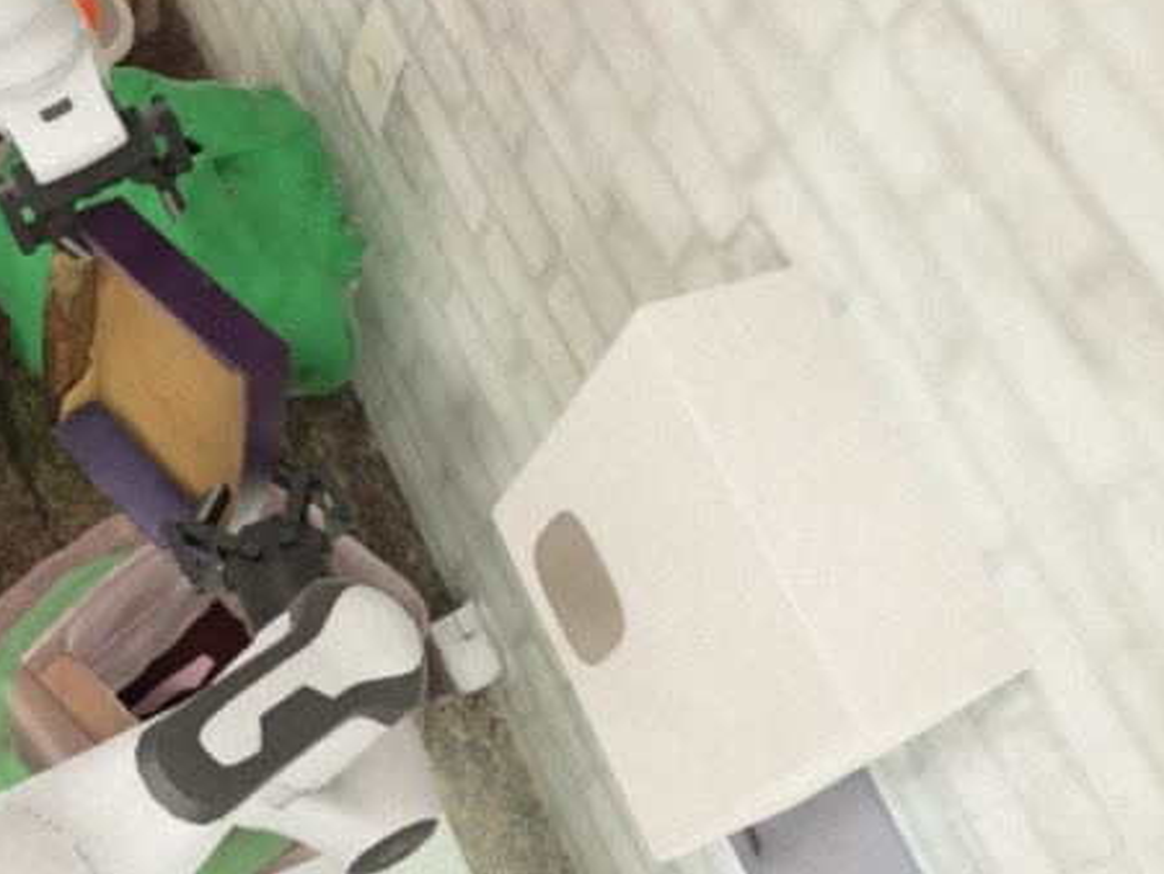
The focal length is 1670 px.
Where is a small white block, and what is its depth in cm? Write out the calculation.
Position in the image: (461, 637)
Endpoints: (437, 613), (470, 695)
Apparent size = sqrt((470 - 437)^2 + (695 - 613)^2) = 88 px
True size: about 9.0 cm
Depth = focal length * true size / apparent size = 1670 * 9.0 / 88 = 170.8 cm
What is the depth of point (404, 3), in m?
1.49
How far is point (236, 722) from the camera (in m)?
0.90
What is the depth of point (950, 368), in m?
0.98
